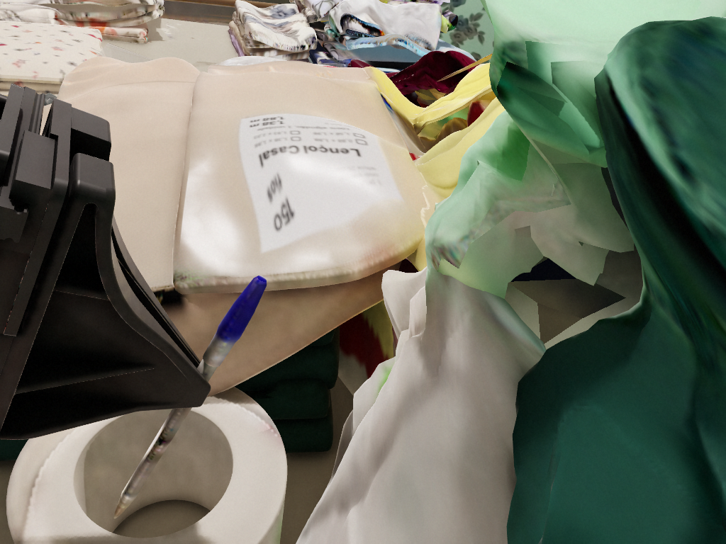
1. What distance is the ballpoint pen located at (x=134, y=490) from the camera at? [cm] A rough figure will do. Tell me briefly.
Roughly 26 centimetres from the viewpoint.
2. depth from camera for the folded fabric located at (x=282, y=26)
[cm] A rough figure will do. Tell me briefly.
Somewhere near 119 centimetres.
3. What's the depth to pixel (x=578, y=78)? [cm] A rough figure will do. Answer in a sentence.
I'd say 15 centimetres.
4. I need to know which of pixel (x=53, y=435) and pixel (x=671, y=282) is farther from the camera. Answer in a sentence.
Pixel (x=53, y=435) is further away.
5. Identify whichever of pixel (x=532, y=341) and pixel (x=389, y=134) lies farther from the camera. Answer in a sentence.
Pixel (x=389, y=134) is more distant.
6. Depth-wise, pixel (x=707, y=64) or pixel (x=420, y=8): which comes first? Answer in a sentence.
That's pixel (x=707, y=64).
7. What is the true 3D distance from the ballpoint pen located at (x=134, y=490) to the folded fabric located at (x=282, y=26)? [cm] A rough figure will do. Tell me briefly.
Around 114 centimetres.
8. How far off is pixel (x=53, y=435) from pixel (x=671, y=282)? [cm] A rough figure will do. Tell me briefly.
Around 29 centimetres.
